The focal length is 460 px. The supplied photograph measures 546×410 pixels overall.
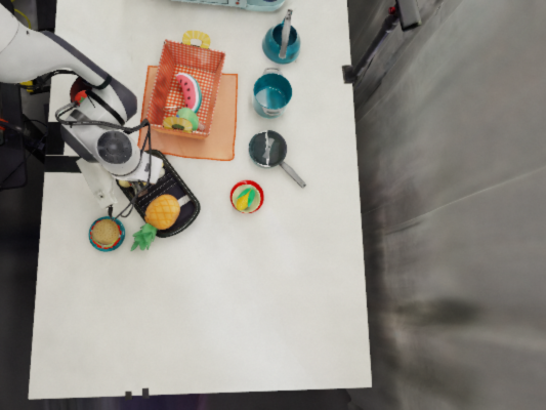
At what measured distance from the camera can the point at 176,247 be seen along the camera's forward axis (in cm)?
130.3

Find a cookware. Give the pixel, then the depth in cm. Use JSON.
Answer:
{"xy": [269, 142], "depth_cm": 135.0}

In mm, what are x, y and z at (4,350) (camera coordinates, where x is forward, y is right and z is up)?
(1901, -1123, -607)

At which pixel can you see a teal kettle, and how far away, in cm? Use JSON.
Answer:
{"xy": [284, 51], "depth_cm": 136.7}

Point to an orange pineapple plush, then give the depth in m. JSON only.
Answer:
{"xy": [155, 212], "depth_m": 1.230}

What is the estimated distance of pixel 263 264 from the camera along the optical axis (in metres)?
1.326

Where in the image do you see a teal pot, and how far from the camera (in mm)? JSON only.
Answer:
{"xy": [275, 88], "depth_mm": 1434}

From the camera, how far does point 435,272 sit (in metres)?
1.118

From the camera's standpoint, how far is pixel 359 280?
53.29 inches

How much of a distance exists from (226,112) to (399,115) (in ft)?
1.660

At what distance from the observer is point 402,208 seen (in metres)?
1.362

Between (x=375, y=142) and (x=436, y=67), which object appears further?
(x=375, y=142)

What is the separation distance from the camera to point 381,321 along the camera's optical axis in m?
1.514

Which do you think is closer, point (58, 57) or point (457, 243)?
point (58, 57)

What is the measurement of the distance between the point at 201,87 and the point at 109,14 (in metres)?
0.371

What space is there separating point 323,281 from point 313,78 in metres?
0.628

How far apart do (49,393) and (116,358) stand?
0.185 m

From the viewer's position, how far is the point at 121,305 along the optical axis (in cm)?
125.2

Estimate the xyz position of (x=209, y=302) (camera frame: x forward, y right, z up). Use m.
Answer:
(1.285, -0.177, -0.272)

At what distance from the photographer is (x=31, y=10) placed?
220.8cm
